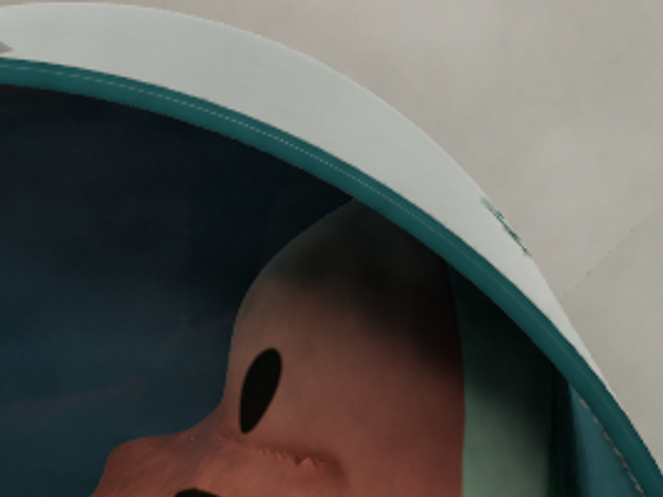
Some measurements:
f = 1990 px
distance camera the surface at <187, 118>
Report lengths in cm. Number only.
13.3
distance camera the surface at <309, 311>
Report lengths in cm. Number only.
17.8
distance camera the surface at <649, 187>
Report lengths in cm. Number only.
24.2
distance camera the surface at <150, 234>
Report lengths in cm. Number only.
21.5
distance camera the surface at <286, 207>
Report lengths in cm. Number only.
21.4
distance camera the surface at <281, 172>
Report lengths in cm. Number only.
21.3
